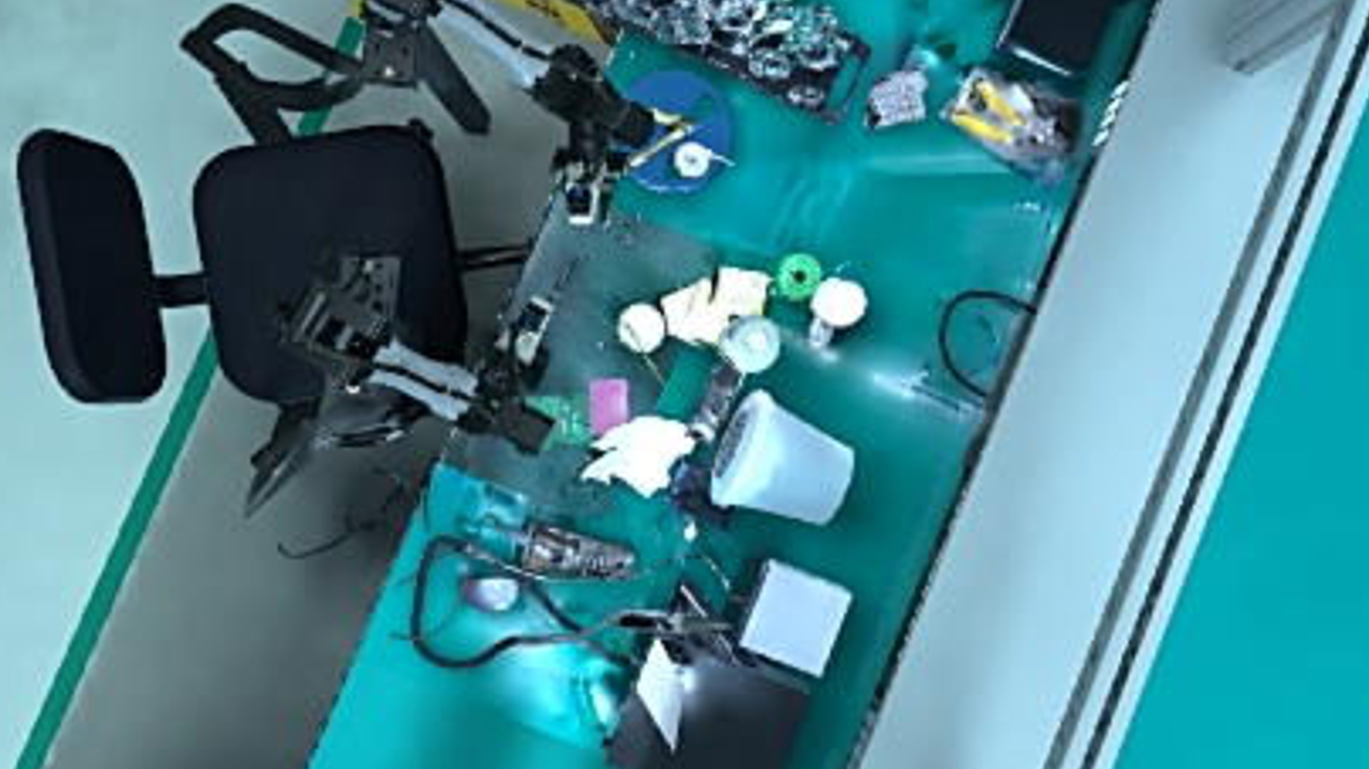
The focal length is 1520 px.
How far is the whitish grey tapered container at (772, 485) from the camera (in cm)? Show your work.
Physical size ≈ 18.2 cm
Opposite edges: (719, 450), (825, 521)
Size in the image = sqrt((825 - 719)^2 + (521 - 450)^2) = 128 px
Depth = focal length * physical size / size in the image = 1520 * 18.2 / 128 = 216.1 cm
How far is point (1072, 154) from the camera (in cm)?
229.6
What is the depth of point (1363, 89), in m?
1.354
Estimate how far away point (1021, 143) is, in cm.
229.1
